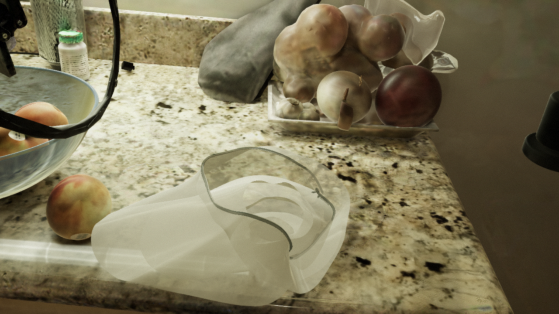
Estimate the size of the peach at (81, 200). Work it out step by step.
Real span ~ 6.9 cm
Edges: (55, 232), (99, 180)
Apparent span = sqrt((99 - 55)**2 + (232 - 180)**2) = 68 px
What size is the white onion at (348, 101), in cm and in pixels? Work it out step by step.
Real span ~ 8.8 cm
Edges: (326, 75), (362, 118)
Apparent span = sqrt((362 - 326)**2 + (118 - 75)**2) = 56 px
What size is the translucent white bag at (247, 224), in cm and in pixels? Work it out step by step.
Real span ~ 22.4 cm
Edges: (138, 201), (342, 244)
Apparent span = sqrt((342 - 138)**2 + (244 - 201)**2) = 208 px
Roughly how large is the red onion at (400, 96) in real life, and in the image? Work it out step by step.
Real span ~ 10.4 cm
Edges: (375, 96), (441, 96)
Apparent span = 441 - 375 = 66 px
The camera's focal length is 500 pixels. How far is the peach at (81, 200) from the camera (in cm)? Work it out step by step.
Depth = focal length * real span / apparent span = 500 * 6.9 / 68 = 50.7 cm
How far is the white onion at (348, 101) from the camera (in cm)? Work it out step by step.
Depth = focal length * real span / apparent span = 500 * 8.8 / 56 = 78.6 cm
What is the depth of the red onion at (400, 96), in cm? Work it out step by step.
Depth = focal length * real span / apparent span = 500 * 10.4 / 66 = 78.8 cm
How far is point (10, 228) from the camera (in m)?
0.553
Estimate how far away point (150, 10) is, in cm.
100.5
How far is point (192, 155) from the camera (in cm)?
72.2
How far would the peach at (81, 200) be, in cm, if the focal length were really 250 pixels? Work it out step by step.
Depth = focal length * real span / apparent span = 250 * 6.9 / 68 = 25.4 cm
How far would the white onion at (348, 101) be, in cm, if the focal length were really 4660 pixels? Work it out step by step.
Depth = focal length * real span / apparent span = 4660 * 8.8 / 56 = 732.3 cm
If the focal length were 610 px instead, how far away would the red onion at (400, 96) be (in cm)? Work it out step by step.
Depth = focal length * real span / apparent span = 610 * 10.4 / 66 = 96.1 cm
